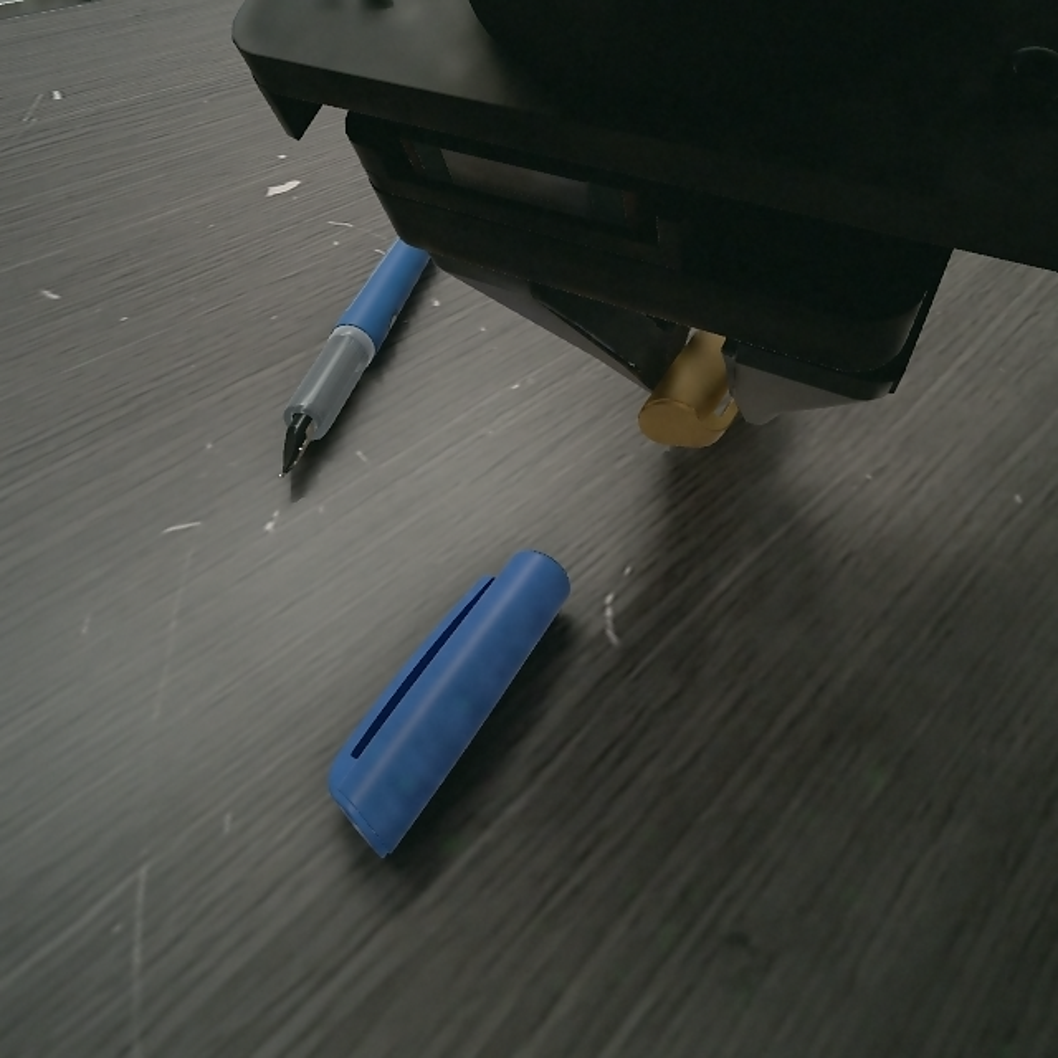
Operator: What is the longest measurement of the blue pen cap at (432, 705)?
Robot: 56 mm
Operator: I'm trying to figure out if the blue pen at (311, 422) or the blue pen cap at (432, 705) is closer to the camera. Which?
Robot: The blue pen cap
